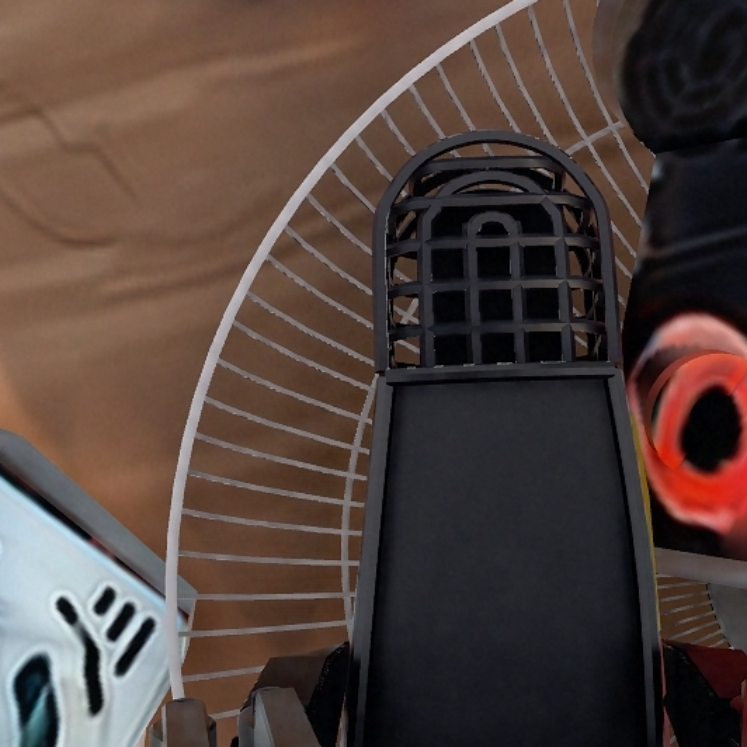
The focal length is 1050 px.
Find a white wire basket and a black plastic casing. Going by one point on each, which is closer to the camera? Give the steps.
White wire basket: pixel (496, 18), depth ≈ 28.8 cm
Black plastic casing: pixel (559, 618), depth ≈ 20.8 cm
Depths: 20.8 < 28.8
Answer: black plastic casing
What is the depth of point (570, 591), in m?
0.209
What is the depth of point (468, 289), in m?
0.228
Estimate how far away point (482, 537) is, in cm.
21.2
